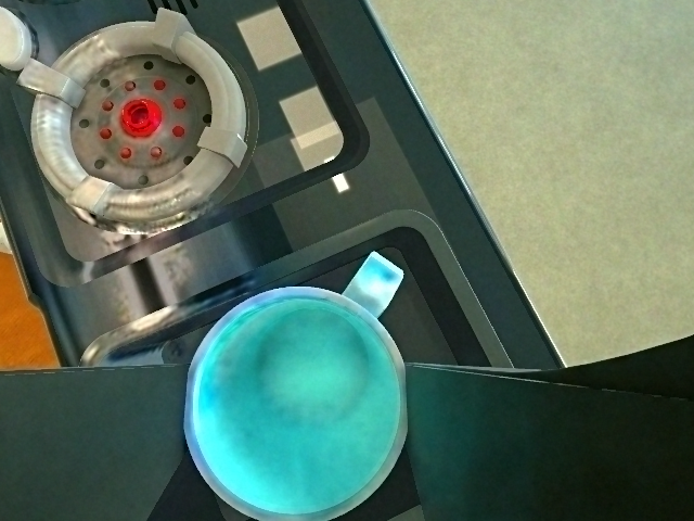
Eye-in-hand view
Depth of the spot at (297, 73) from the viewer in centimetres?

11.6 centimetres

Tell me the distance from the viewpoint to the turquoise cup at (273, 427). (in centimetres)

9.9 centimetres

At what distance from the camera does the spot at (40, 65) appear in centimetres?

10.4 centimetres

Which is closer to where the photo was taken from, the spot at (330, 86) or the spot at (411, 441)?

The spot at (411, 441)

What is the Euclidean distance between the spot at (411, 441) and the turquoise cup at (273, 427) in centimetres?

5.4 centimetres

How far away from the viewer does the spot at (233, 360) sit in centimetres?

9.2 centimetres

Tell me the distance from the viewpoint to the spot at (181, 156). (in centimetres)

10.9 centimetres

